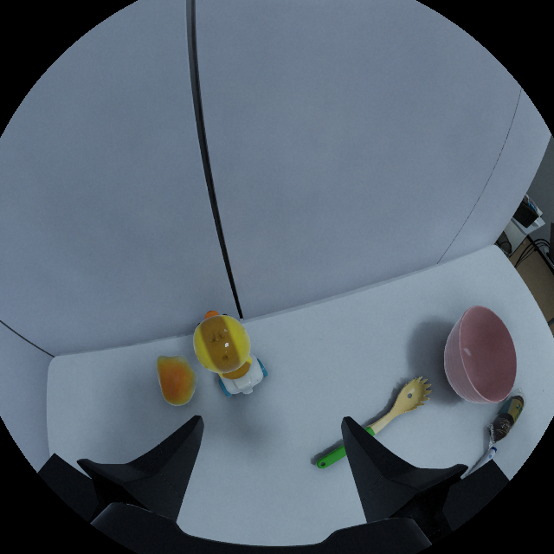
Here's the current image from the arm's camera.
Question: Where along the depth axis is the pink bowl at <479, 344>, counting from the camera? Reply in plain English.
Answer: Looks like 0.230 metres.

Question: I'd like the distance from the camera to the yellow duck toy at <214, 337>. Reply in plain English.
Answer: Approximately 0.153 metres.

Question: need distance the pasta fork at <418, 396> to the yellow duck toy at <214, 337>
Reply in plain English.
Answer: It's about 0.271 metres.

